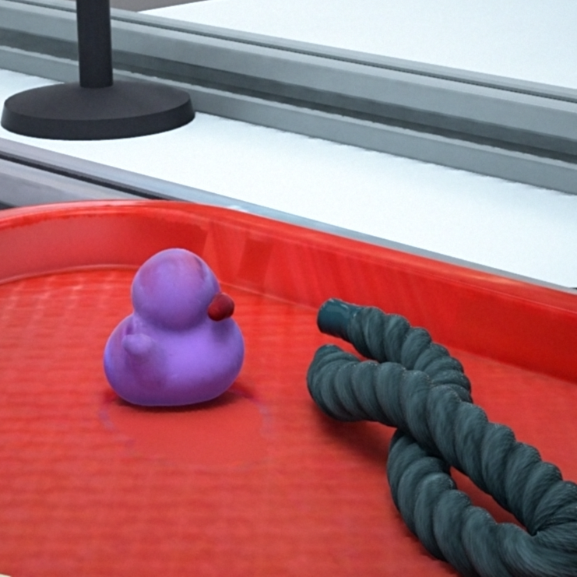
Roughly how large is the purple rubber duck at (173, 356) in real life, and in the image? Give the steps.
Physical size ≈ 3.4 cm
Endpoints: (153, 405), (210, 269)
Size in the image = √((210 - 153)² + (405 - 269)²) = 147 px
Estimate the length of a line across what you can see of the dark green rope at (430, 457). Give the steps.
Physical size ≈ 2.5 cm
Endpoints: (391, 495), (482, 408)
Size in the image = √((482 - 391)² + (495 - 408)²) = 126 px
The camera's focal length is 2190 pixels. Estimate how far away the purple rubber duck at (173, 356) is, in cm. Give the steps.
Depth = focal length · physical size / size in the image = 2190 · 3.4 / 147 = 50.7 cm
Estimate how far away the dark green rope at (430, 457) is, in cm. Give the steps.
Depth = focal length · physical size / size in the image = 2190 · 2.5 / 126 = 43.5 cm
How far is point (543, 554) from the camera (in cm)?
39.6
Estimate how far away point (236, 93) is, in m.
0.89
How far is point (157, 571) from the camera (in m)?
0.42
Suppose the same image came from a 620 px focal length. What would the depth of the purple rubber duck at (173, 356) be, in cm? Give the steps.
Depth = focal length · physical size / size in the image = 620 · 3.4 / 147 = 14.3 cm
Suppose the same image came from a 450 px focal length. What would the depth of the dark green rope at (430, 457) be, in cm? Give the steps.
Depth = focal length · physical size / size in the image = 450 · 2.5 / 126 = 8.9 cm
